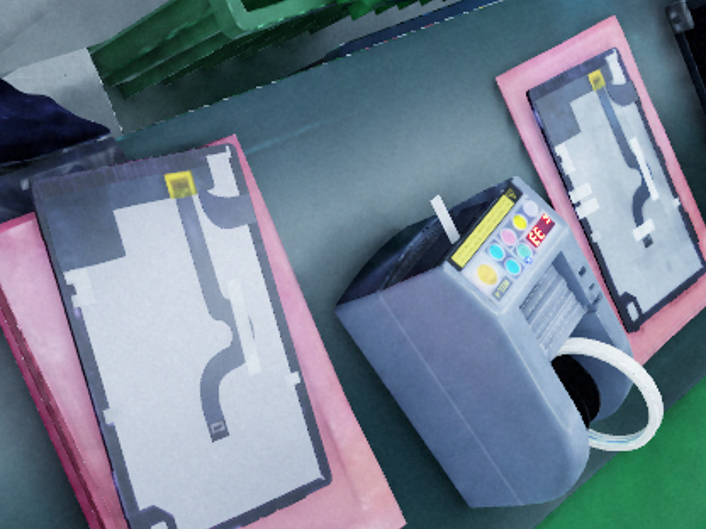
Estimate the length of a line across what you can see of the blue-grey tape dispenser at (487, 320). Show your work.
True span: about 20.1 cm
Edge pixels: (419, 222), (585, 462)
Span in the image = sqrt((585 - 419)^2 + (462 - 222)^2) = 292 px
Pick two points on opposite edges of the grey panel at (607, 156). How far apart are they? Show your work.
True span: about 23.3 cm
Edge pixels: (570, 67), (669, 303)
Span in the image = sqrt((669 - 570)^2 + (303 - 67)^2) = 256 px
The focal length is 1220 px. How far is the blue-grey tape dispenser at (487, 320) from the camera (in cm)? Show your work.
Depth = focal length * true span / span in the image = 1220 * 20.1 / 292 = 84.0 cm
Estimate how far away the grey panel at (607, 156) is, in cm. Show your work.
Depth = focal length * true span / span in the image = 1220 * 23.3 / 256 = 111.0 cm
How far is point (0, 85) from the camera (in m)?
0.817
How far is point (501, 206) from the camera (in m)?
0.819
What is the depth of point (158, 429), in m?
0.719
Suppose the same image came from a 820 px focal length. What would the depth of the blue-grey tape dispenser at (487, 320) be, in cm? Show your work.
Depth = focal length * true span / span in the image = 820 * 20.1 / 292 = 56.4 cm
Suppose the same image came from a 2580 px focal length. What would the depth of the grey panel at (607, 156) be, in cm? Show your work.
Depth = focal length * true span / span in the image = 2580 * 23.3 / 256 = 234.8 cm
